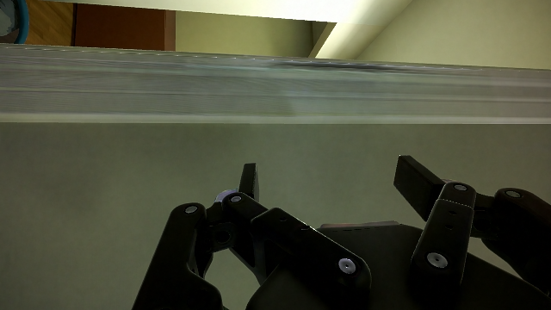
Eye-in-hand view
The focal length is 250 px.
1. Quick check: how far is point column 294, row 283 from point column 411, row 11 (m)? Answer in JSON.
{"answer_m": 1.820}
2. Which is nearer to the camera, would you say: point column 21, row 24 or point column 411, row 11? Answer in JSON.
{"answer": "point column 21, row 24"}
3. Depth estimate for point column 337, row 297, please. (Unit: m) Answer in JSON.
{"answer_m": 0.069}
4. How far back from the lens is point column 340, row 270 (m)? Answer in JSON.
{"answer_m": 0.069}
5. Report the point-to-point distance between point column 21, row 24 and point column 340, row 270. (Unit: m) Answer in JSON.
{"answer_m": 1.726}
6. Depth estimate for point column 294, row 283, please. (Unit: m) Answer in JSON.
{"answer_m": 0.073}
